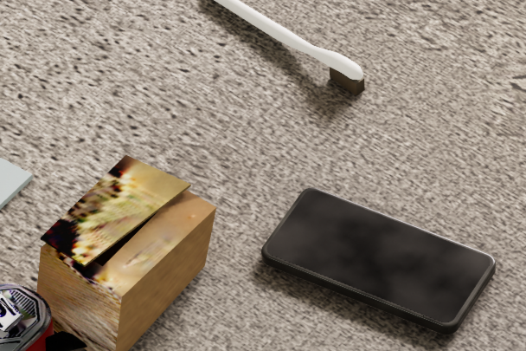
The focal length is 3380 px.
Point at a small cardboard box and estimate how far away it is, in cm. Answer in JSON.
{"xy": [95, 268], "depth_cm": 221.5}
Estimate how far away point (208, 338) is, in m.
2.267
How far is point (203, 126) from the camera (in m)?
2.397
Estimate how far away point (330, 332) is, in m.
2.271
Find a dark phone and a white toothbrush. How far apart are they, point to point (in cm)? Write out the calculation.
Dark phone: at (409, 256), depth ~ 230.3 cm
White toothbrush: at (340, 64), depth ~ 240.9 cm
Gap in the image plane ~ 14.3 cm
Depth gap = 240.9 - 230.3 = 10.6 cm
Straight-line distance = sqrt(gap in the image plane**2 + depth gap**2) = sqrt(14.3**2 + 10.6**2) = 17.8 cm
